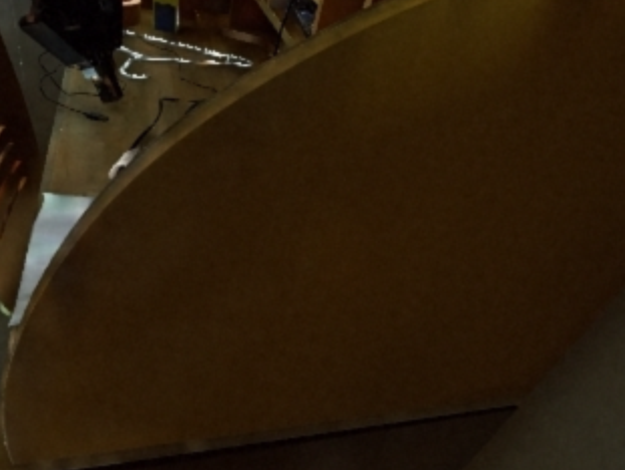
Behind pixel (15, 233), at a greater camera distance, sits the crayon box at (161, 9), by 9.3 inches.
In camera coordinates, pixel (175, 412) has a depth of 14.1 inches.
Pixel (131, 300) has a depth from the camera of 10.7 inches.
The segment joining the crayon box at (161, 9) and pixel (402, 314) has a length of 41.8 inches.
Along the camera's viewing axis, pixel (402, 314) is 14.1 inches out.
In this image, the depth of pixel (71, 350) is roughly 11.2 inches.
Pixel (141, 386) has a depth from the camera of 12.8 inches.
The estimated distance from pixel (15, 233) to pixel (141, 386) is 29.1 inches.
